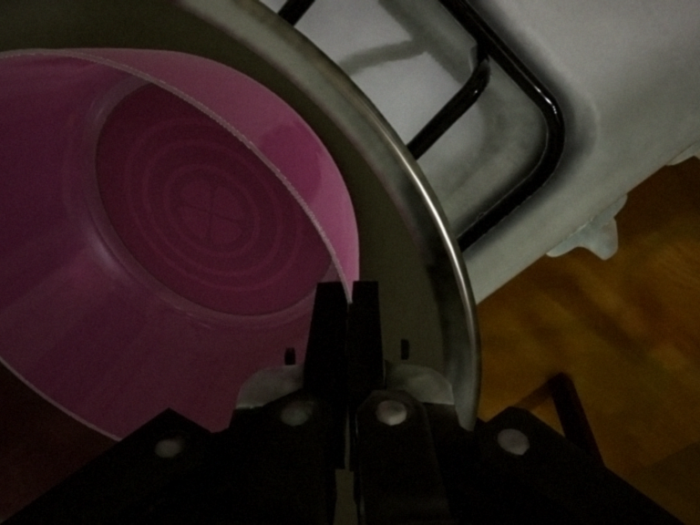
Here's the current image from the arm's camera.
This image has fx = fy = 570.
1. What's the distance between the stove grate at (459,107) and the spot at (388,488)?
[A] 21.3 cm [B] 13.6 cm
[B] 13.6 cm
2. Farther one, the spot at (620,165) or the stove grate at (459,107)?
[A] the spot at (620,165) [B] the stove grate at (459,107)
[A] the spot at (620,165)
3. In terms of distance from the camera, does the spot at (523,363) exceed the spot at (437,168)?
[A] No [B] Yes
[B] Yes
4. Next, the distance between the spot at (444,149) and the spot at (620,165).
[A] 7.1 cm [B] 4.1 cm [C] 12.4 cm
[A] 7.1 cm
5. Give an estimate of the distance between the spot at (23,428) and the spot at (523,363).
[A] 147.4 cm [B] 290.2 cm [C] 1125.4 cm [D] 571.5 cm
[A] 147.4 cm
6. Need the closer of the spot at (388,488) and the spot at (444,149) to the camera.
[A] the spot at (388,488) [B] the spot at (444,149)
[A] the spot at (388,488)
